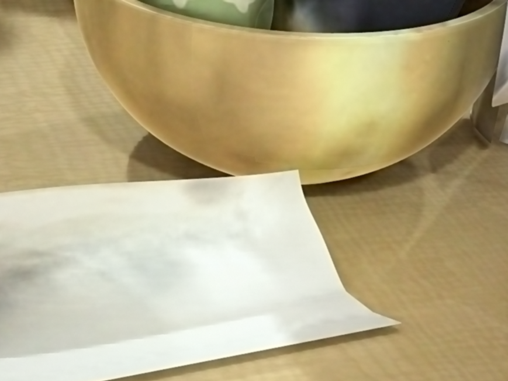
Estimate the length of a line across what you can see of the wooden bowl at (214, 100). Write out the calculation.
True span ≈ 22.3 cm
Opposite edges: (111, 92), (482, 92)
Apparent span = 482 − 111 = 371 px
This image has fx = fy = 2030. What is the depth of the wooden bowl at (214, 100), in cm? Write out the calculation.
Depth = focal length × true span / apparent span = 2030 × 22.3 / 371 = 122.0 cm
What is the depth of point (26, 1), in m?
1.559
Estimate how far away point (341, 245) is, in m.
1.194
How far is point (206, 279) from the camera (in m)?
1.127
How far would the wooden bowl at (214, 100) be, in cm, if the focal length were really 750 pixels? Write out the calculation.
Depth = focal length × true span / apparent span = 750 × 22.3 / 371 = 45.1 cm
